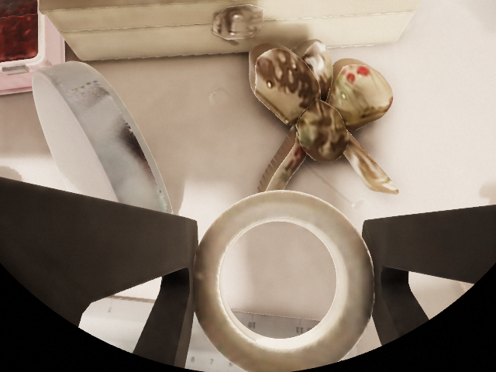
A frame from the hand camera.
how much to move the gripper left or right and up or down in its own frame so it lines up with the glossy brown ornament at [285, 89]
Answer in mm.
right by 14; up by 37

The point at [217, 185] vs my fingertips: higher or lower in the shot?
higher

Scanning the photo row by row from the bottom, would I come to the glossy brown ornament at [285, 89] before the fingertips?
no

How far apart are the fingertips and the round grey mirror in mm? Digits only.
68

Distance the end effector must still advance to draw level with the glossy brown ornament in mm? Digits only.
145

